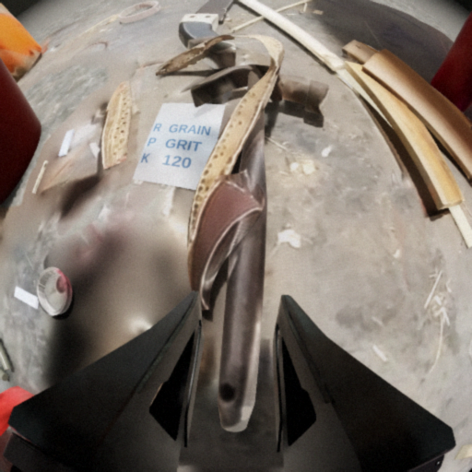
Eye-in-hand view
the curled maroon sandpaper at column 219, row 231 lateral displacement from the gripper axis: 0.5 inches left
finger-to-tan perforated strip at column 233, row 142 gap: 4.7 inches
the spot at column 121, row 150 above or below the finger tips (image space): above
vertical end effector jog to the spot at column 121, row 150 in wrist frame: 1.9 inches up
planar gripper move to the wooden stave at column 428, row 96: 9.1 inches right, 5.2 inches up
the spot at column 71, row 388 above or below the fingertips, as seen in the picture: below
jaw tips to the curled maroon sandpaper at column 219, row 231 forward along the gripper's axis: 2.5 inches
